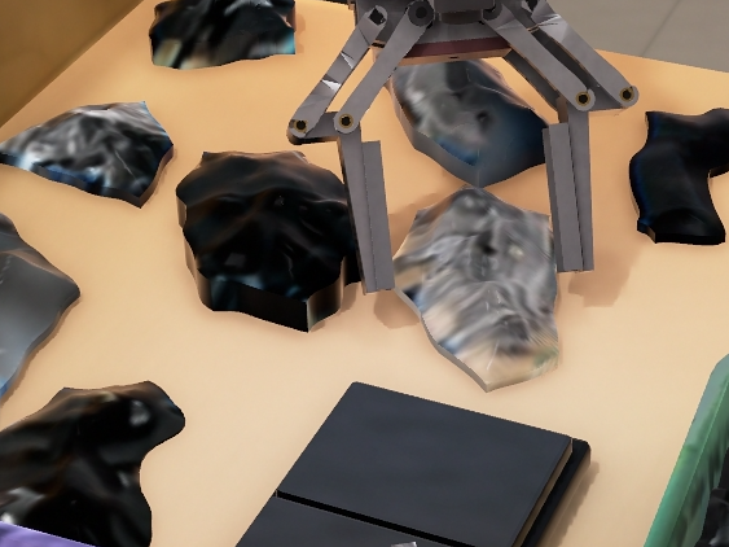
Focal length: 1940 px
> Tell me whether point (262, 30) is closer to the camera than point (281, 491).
no
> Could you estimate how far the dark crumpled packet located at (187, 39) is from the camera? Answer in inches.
38.7 in
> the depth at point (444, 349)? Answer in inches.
31.0 in
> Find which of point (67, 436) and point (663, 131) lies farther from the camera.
point (663, 131)
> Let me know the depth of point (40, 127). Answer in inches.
36.3 in
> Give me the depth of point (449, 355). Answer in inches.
30.9 in
